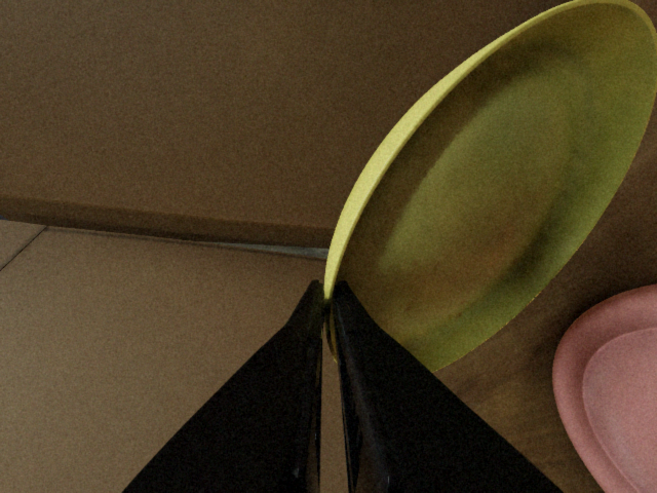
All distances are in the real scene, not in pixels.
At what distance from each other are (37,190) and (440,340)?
0.62 metres

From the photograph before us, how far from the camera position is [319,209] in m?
0.48

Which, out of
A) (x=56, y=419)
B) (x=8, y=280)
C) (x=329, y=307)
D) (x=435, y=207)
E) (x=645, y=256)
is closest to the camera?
(x=329, y=307)

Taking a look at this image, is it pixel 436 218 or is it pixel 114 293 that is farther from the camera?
pixel 114 293

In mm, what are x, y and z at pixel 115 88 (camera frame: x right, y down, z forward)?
(-262, -194, 297)

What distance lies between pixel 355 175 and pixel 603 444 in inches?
15.65

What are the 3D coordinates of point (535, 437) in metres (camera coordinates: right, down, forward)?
(0.206, 0.189, 0.240)

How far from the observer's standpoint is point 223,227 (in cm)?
51.4

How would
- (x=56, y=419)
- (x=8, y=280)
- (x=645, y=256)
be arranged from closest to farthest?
(x=645, y=256)
(x=56, y=419)
(x=8, y=280)

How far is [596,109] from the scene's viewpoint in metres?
0.12

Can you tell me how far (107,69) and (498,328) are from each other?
1.572ft

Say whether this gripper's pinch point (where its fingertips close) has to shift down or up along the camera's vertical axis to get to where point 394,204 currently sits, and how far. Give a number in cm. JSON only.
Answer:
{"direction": "up", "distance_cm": 3.7}

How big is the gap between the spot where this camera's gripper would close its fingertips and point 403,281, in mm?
50

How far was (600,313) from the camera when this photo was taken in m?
0.19

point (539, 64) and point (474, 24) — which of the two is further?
point (474, 24)

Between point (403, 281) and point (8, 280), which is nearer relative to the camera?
point (403, 281)

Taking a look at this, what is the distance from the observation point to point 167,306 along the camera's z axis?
397mm

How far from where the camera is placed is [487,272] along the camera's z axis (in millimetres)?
167

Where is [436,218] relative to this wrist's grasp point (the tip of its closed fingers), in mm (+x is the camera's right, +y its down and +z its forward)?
(51, -33, 13)

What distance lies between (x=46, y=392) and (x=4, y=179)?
34.0 cm

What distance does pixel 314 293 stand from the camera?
0.275 feet

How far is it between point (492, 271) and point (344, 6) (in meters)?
0.30

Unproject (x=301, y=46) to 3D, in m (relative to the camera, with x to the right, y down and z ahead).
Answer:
(-0.031, -0.231, 0.280)

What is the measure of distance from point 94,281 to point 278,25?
457 mm

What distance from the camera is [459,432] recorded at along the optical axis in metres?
0.04

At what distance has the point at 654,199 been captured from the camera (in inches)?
7.29

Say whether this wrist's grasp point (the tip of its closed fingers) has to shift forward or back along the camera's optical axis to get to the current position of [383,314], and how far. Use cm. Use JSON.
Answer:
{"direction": "forward", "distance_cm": 3.7}
